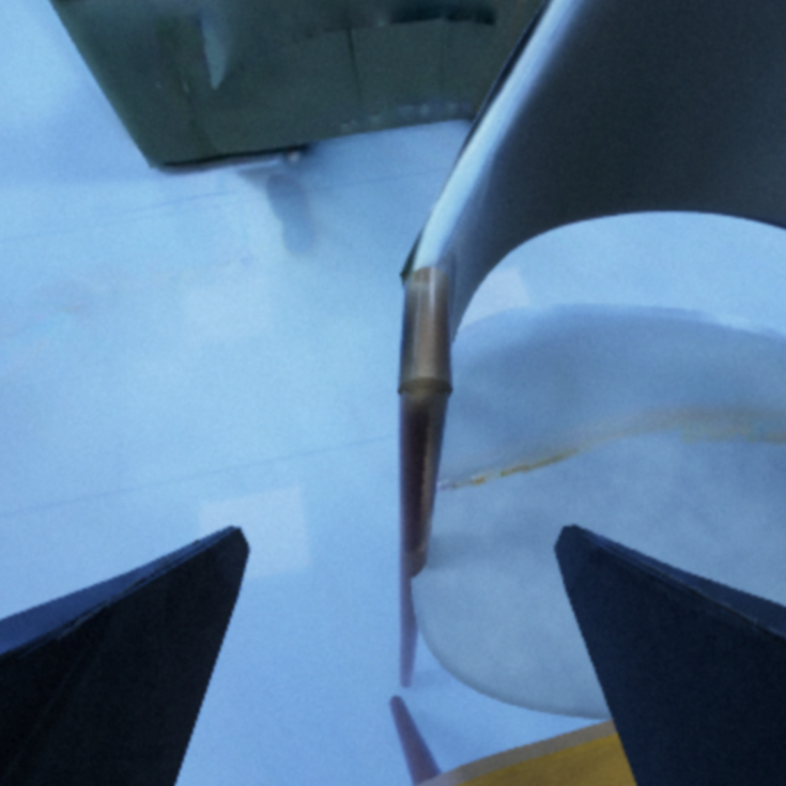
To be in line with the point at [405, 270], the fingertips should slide 3 mm to the right.
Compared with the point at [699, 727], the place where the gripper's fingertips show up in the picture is higher.
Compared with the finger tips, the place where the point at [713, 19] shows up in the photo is higher.
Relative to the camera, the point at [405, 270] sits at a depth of 260 mm.
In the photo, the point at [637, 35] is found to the right of the gripper.
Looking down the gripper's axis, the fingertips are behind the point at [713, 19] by 344 mm.
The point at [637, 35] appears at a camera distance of 298 mm.
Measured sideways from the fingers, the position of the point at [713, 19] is 217 mm to the right.
